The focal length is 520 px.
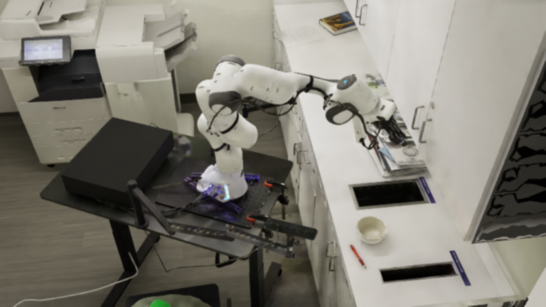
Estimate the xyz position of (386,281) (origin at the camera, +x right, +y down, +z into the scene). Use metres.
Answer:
(0.458, 0.518, 2.108)

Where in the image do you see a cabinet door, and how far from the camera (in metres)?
(463, 99), 1.586 metres

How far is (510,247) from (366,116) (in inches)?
31.69

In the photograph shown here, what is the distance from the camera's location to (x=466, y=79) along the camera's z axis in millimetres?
1557

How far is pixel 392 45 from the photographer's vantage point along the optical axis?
7.173 ft

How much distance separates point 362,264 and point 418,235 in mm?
309

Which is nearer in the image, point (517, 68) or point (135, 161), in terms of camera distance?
point (517, 68)

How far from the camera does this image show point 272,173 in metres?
2.44

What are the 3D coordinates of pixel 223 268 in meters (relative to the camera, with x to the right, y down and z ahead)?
(-0.302, 0.705, 3.186)

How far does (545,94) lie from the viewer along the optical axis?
127.3 cm

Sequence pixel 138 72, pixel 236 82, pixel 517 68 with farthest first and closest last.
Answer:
pixel 138 72 → pixel 236 82 → pixel 517 68

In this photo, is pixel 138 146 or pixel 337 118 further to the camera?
pixel 138 146

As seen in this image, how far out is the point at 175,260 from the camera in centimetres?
323.3

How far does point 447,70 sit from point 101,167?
4.956ft

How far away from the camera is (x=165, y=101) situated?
3.48 m

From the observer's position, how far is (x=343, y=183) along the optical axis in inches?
99.35

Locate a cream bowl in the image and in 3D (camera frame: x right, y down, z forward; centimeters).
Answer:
(377,231), at (45.9, 34.1, 228.5)

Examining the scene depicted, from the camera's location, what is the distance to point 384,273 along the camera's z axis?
2.16 meters

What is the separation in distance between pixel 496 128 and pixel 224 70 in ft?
2.85
